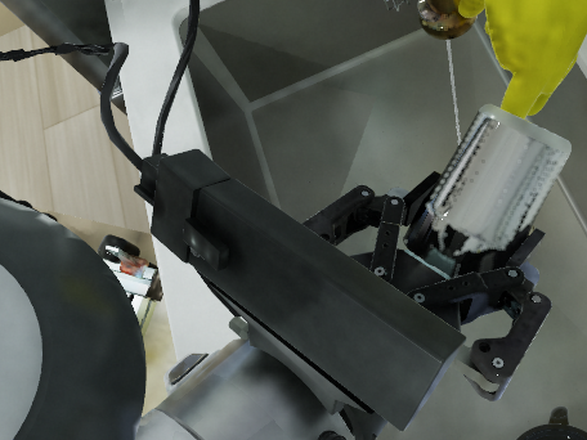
1. Where along the depth axis is the spot at pixel (66, 97), counting from the camera?
2.077 m, roughly.
2. I want to know how far the spot at pixel (308, 203) is from the camera.
Depth: 0.876 m.
3. The spot at pixel (88, 322) or the spot at pixel (301, 308), which one's closer?
The spot at pixel (88, 322) is nearer the lens.
4. Which one is more in the foreground, the spot at pixel (506, 248) or the spot at pixel (80, 12)?
Going with the spot at pixel (506, 248).
5. Distance of the spot at pixel (416, 147) from the lens?
It's 0.859 m away.
6. Give me the direct distance from the spot at pixel (66, 97) to the spot at pixel (506, 248).
I get 2.015 m.
7. What's the as-the-crow-flies distance from the spot at pixel (88, 322) to the spot at pixel (416, 147)?
I'd say 0.760 m.
